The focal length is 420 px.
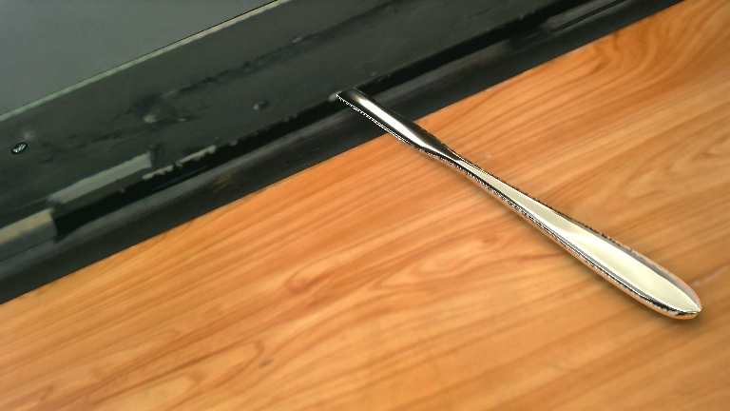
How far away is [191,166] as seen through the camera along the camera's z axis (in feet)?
0.73

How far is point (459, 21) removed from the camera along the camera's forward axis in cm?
24.2

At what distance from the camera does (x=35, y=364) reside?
0.552ft

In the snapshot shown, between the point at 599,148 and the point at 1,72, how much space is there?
41.9 centimetres

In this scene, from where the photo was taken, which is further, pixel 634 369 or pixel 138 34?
pixel 138 34

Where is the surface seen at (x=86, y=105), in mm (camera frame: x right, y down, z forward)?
(-178, -64, 269)

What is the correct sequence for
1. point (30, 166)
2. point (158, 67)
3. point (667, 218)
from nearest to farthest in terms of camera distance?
point (667, 218), point (30, 166), point (158, 67)

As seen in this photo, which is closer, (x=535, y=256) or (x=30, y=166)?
(x=535, y=256)

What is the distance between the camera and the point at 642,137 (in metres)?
0.17

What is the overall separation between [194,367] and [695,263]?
174mm

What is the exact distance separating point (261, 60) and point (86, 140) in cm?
11.4

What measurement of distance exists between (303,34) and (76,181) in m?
0.15

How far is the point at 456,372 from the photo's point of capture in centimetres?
13.2

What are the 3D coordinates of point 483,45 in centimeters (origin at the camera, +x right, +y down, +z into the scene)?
(6.6, -9.0, 23.6)

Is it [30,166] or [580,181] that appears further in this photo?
[30,166]

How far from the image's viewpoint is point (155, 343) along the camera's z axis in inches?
6.38

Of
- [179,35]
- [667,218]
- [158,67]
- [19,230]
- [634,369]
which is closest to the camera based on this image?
[634,369]

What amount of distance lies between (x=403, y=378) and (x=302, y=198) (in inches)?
3.54

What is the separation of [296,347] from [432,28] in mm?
190

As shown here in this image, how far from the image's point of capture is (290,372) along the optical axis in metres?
0.14

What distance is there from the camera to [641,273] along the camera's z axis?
0.13m

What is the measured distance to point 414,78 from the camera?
235mm

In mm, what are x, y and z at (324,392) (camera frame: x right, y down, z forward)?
(-13, 61, 138)
